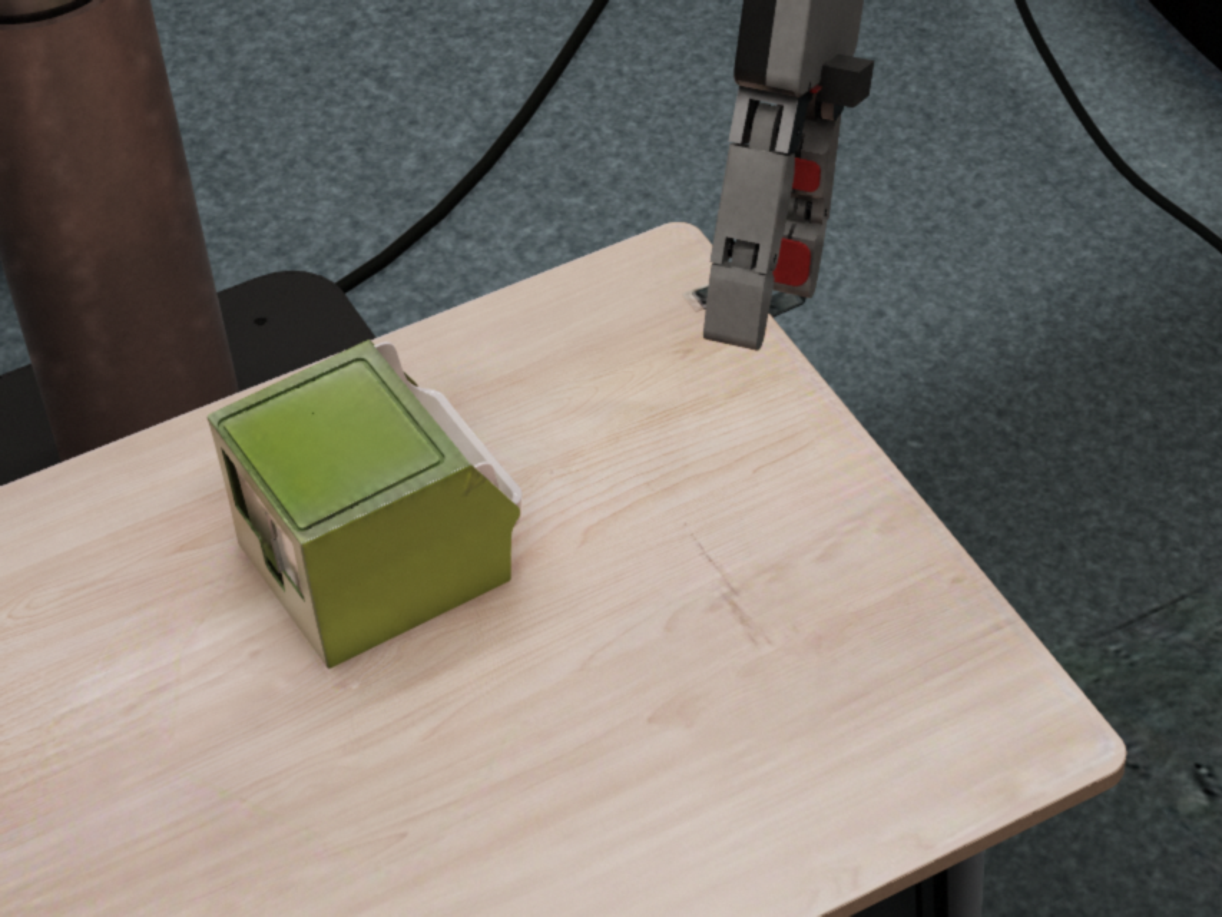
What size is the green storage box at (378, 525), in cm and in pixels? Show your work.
Actual span ≈ 18.6 cm
Endpoints: (302, 369), (425, 621)
Span in pixels = √((425 − 302)² + (621 − 369)²) = 280 px
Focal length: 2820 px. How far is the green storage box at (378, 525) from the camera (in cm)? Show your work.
Distance = focal length × actual span ÷ span in pixels = 2820 × 18.6 ÷ 280 = 187.3 cm
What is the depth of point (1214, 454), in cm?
280.2
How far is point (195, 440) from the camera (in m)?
2.009
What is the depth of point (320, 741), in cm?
182.1
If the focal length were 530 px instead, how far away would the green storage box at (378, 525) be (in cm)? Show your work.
Distance = focal length × actual span ÷ span in pixels = 530 × 18.6 ÷ 280 = 35.2 cm
